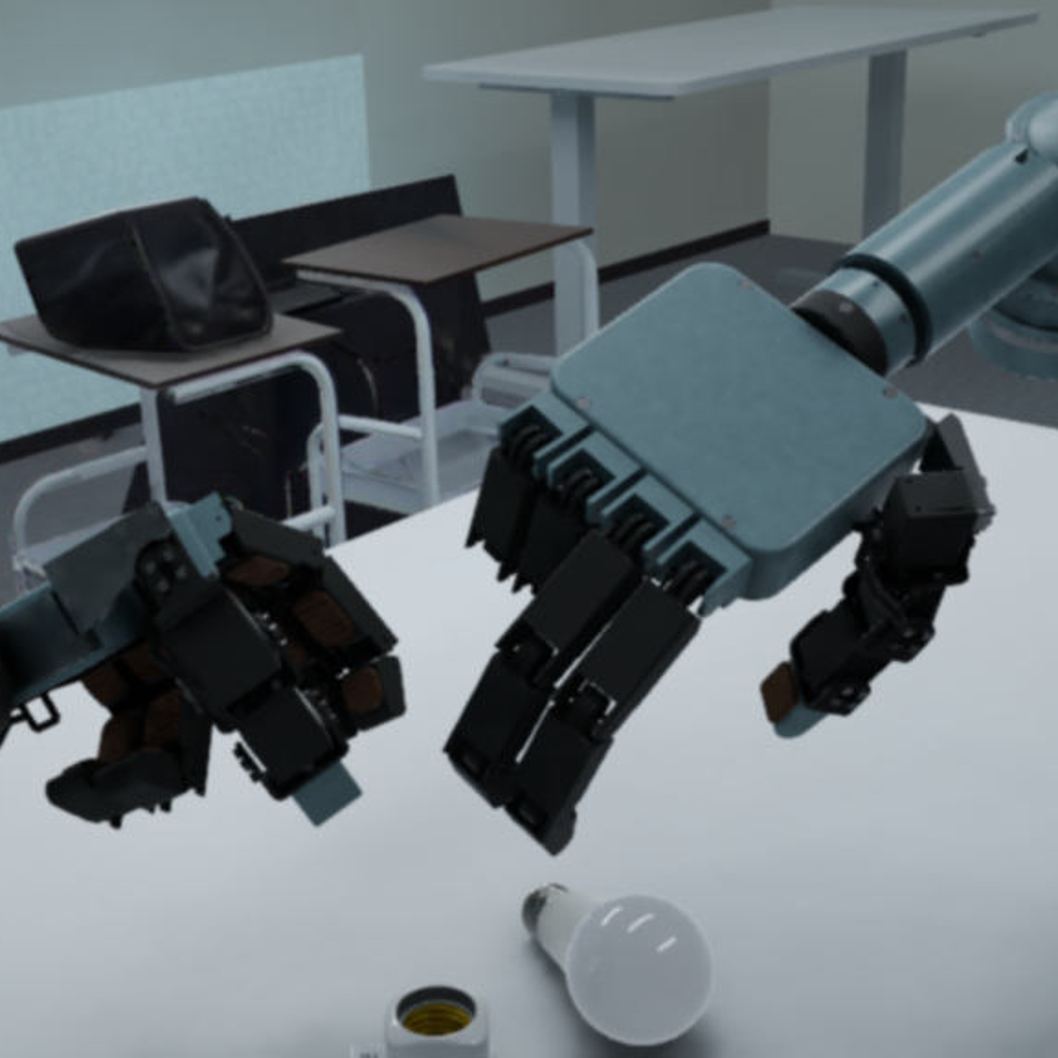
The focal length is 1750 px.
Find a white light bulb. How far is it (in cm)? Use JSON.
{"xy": [625, 950], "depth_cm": 69.8}
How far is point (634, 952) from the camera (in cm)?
69.7
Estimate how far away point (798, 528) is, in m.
0.568
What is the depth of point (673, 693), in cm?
102.5
